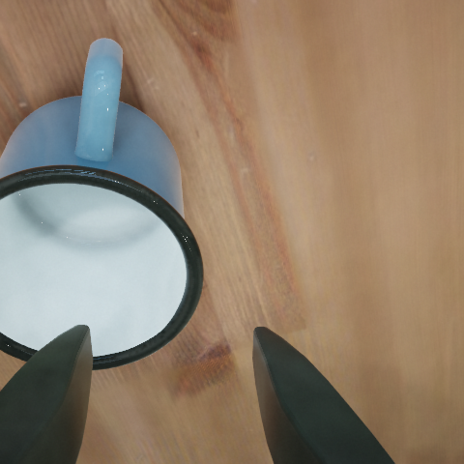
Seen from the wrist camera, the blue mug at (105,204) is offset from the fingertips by 4 cm to the left.
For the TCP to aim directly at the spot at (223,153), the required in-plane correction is 2 cm to the right and 2 cm up.
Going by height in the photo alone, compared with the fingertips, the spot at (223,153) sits higher.
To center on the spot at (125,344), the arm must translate left.
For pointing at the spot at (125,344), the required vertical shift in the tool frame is down.
